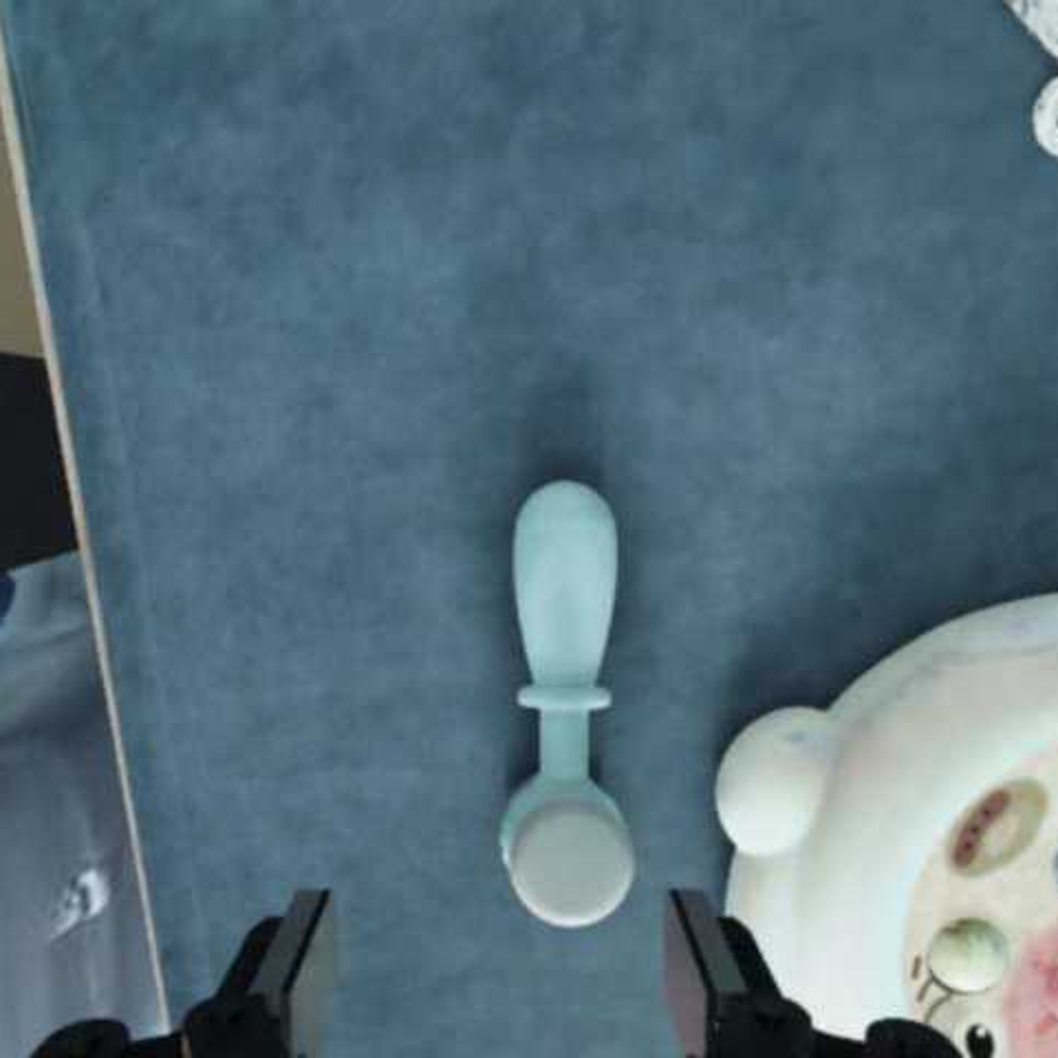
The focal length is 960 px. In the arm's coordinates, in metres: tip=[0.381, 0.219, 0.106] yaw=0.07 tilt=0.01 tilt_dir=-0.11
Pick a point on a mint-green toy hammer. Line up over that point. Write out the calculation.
Mint-green toy hammer: pixel (552, 836)
Spot straight below the gripper: (500, 718)
Gap right in the image ~ 0.014 m
Gap up in the image ~ -0.011 m
Image right, in the arm's axes = (cos(yaw), sin(yaw)) = (cos(0.07), sin(0.07)) = (0.998, 0.070)
Image up, in the arm's axes = (-sin(yaw), cos(yaw)) = (-0.070, 0.998)
Move = gap right * image right + gap up * image up = 0.014 * (0.998, 0.070) + (-0.011) * (-0.070, 0.998) = (0.015, -0.010) m
Target = tip + move = (0.381, 0.219) + (0.015, -0.010) = (0.396, 0.209) m
Length of the move = sqrt(0.015**2 + (-0.010)**2) = 0.018 m
Lined up before moving (within 0.02 m)? 0.018 < 0.02, so yes
